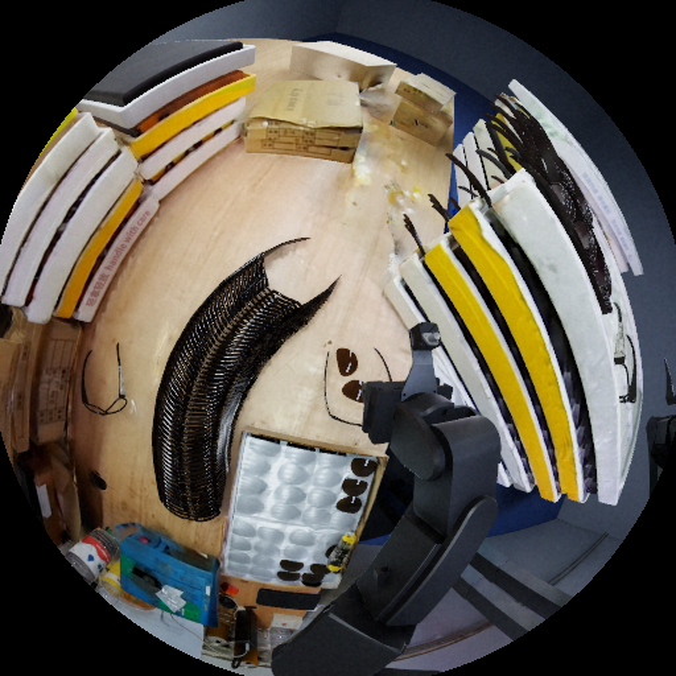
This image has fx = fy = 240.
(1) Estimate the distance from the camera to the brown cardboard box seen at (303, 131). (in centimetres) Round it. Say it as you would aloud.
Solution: Forty-eight centimetres.
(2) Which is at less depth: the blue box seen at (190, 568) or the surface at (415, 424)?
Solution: The surface at (415, 424).
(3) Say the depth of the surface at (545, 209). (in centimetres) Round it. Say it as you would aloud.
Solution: Fourteen centimetres.
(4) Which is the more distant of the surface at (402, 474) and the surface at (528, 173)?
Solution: The surface at (402, 474).
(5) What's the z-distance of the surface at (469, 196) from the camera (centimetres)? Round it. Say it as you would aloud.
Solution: Fifty-four centimetres.
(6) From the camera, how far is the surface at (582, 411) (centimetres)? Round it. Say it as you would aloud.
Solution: Twenty-three centimetres.
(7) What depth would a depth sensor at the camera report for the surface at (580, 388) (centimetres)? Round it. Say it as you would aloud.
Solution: Twenty-two centimetres.
